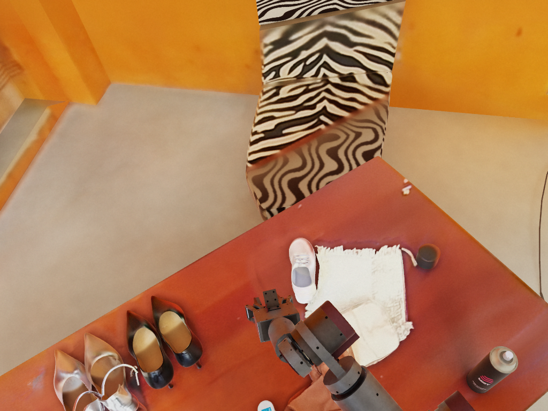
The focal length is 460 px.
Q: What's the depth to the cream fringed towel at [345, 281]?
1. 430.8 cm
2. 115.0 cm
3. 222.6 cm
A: 2.
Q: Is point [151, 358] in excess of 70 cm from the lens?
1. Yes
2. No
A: 1.
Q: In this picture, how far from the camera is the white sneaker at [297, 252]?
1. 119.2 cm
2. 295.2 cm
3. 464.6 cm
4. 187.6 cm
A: 1.
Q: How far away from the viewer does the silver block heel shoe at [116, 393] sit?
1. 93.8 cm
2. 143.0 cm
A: 1.
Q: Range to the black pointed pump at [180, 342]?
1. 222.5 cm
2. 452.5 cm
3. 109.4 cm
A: 3.
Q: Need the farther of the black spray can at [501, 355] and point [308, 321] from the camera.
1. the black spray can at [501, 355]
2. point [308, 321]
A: 1.
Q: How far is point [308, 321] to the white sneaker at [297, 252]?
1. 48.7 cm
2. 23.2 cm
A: 1.
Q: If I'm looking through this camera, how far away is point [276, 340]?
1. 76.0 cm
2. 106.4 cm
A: 1.
